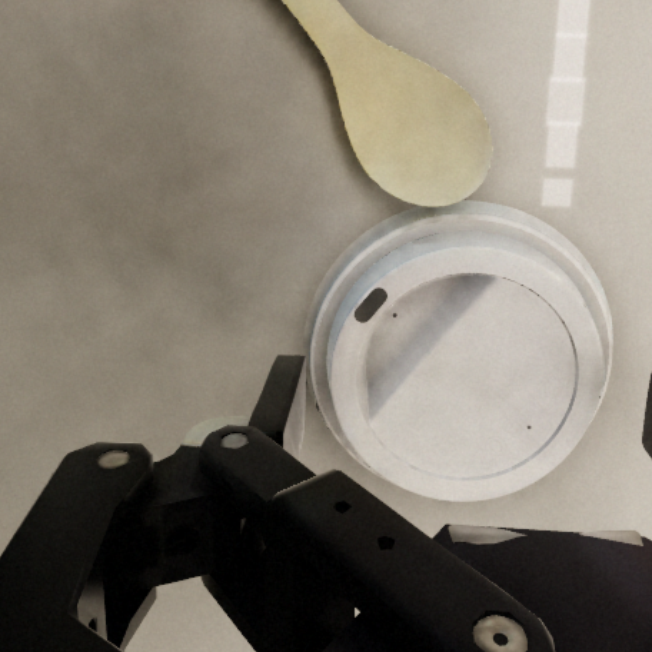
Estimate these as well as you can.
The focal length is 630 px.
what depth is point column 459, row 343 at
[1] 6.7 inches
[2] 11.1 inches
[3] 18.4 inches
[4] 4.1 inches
1
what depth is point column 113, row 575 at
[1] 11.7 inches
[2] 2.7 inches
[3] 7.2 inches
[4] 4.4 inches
4
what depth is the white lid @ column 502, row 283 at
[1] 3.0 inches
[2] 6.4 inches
2
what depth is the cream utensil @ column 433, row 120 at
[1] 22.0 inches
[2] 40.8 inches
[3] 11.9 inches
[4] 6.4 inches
4
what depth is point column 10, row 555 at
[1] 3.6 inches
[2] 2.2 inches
1
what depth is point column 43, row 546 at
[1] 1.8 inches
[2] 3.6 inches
2
